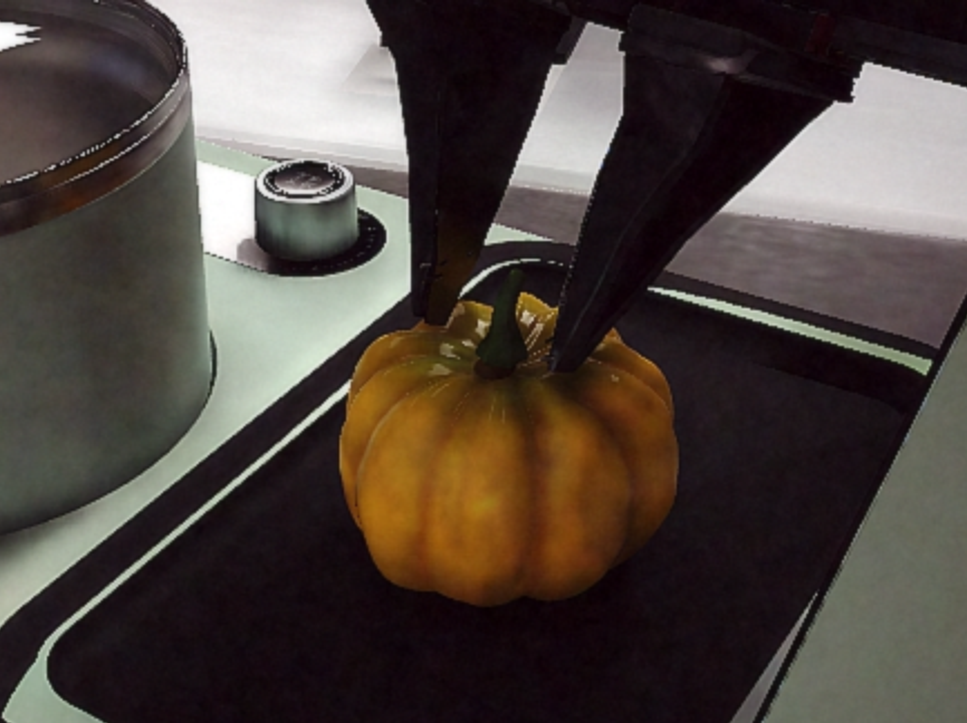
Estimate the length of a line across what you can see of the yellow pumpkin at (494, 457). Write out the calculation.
Actual size: about 8.1 cm
Opposite edges: (359, 526), (662, 373)
Size in the image = sqrt((662 - 359)^2 + (526 - 373)^2) = 339 px
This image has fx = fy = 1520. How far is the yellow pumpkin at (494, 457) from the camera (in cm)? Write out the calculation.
Distance = focal length * actual size / size in the image = 1520 * 8.1 / 339 = 36.3 cm
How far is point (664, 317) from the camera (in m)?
0.467
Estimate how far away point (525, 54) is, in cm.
36.1
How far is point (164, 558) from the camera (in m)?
0.381
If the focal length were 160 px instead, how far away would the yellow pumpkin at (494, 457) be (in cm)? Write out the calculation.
Distance = focal length * actual size / size in the image = 160 * 8.1 / 339 = 3.8 cm
